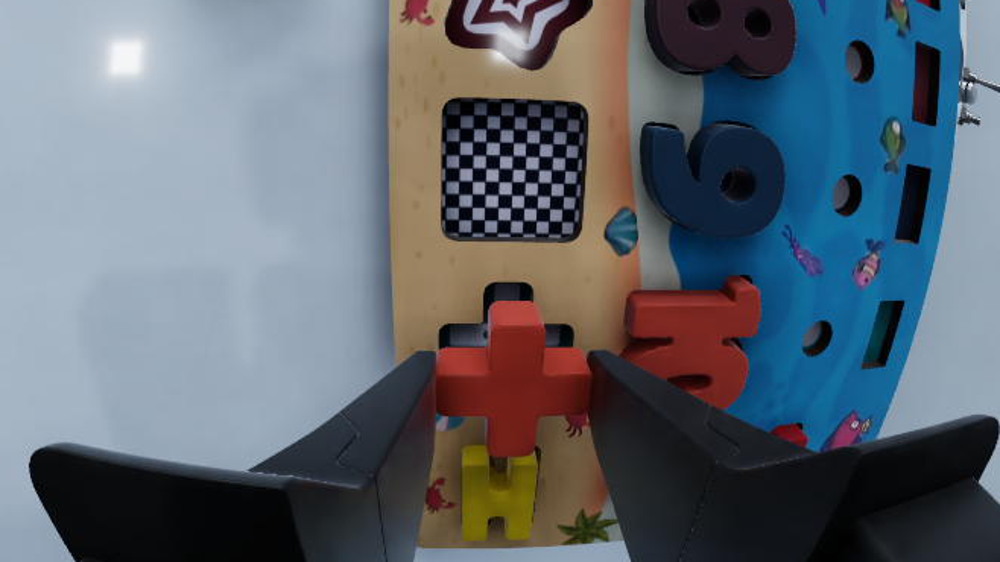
* **the purple number located at x=672, y=0 from fingertips, gripper axes:** 37 mm right, 81 mm up and 14 mm forward
* **the dark blue number located at x=684, y=173 horizontal offset from tool tip:** 41 mm right
* **forward TCP travel left to the dark blue number located at x=684, y=173:** 14 mm
* **Cam view up-or-down from the tool axis for the dark blue number located at x=684, y=173:** up
